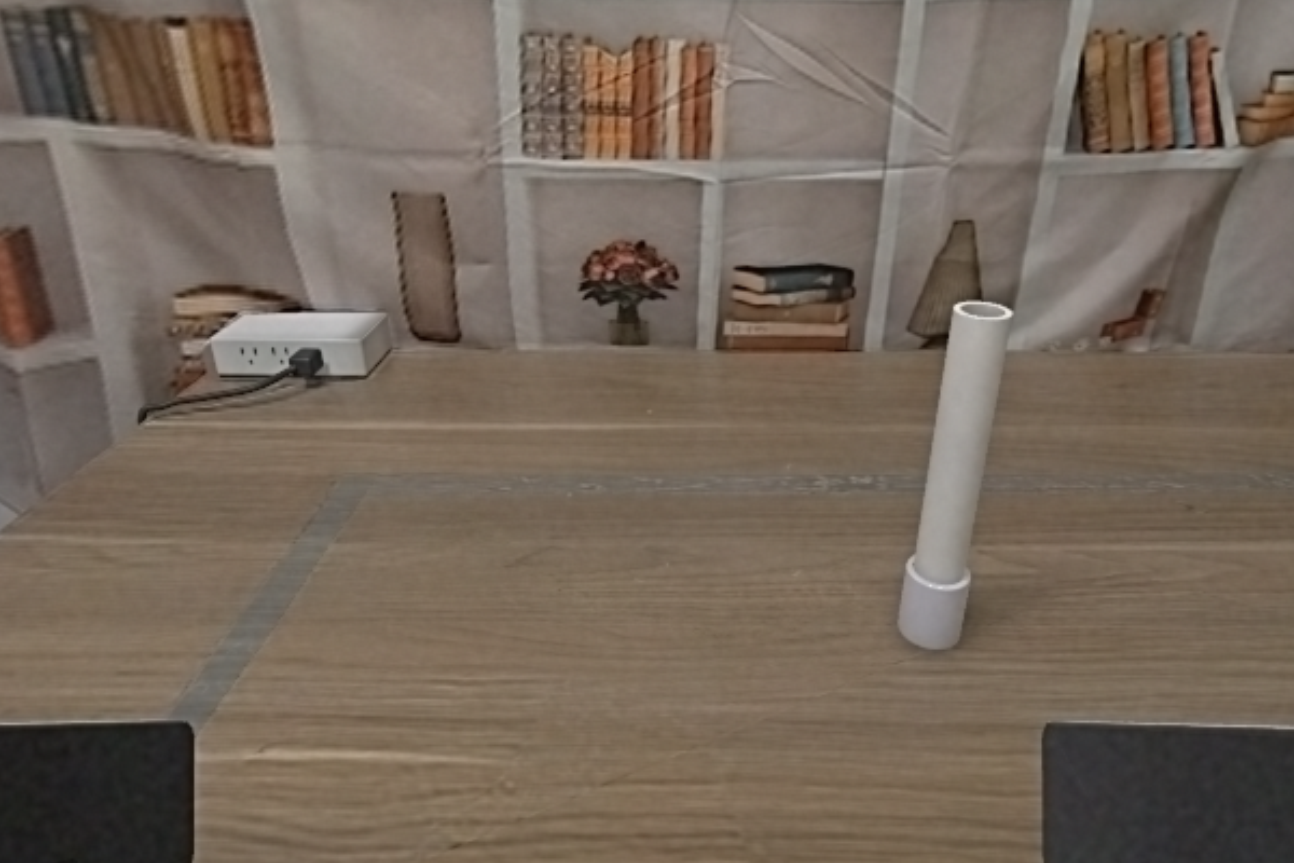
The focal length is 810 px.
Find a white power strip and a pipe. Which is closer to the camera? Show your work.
White power strip: at (268, 341), depth ≈ 76.6 cm
Pipe: at (965, 370), depth ≈ 37.9 cm
Compare the depths: 37.9 < 76.6
Answer: pipe
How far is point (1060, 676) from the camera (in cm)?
42.4
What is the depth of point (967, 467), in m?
0.398
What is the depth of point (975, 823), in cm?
34.7
